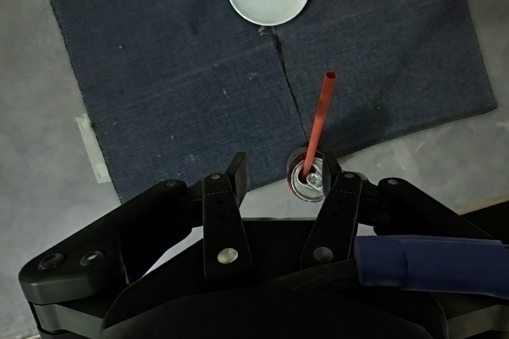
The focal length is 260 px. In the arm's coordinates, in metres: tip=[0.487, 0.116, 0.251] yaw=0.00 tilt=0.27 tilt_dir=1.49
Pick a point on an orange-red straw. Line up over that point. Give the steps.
Orange-red straw: at (318, 126)
Spot straight below the gripper: (285, 143)
Error right in the image ≈ 0.030 m
Error up in the image ≈ 0.026 m
Image right, in the arm's axes = (cos(yaw), sin(yaw)) = (cos(0.00), sin(0.00)) = (1.000, 0.000)
Image up, in the arm's axes = (-sin(yaw), cos(yaw)) = (0.000, 1.000)
Move = error right × image right + error up × image up = 0.030 × (1.000, 0.000) + 0.026 × (0.000, 1.000) = (0.030, 0.026) m
Goal = tip + move = (0.487, 0.116) + (0.030, 0.026) = (0.517, 0.142) m
Distance to move = √(0.030² + 0.026²) = 0.040 m
Lined up before the move (within 0.02 m)? 0.040 ≥ 0.02, so no
